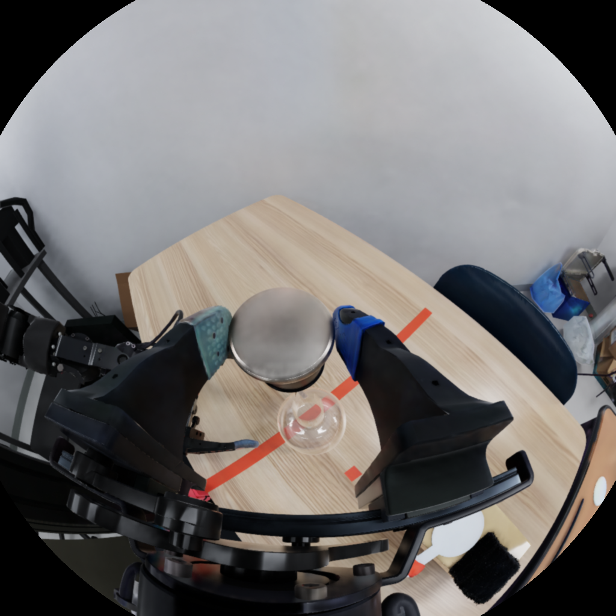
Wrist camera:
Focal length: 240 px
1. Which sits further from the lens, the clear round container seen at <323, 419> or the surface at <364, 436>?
surface at <364, 436>
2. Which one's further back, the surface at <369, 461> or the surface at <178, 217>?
surface at <178, 217>
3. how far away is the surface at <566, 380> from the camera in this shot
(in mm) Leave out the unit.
291
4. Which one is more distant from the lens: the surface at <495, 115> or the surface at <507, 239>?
surface at <507, 239>
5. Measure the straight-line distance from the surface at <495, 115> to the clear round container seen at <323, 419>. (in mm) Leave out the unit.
1127
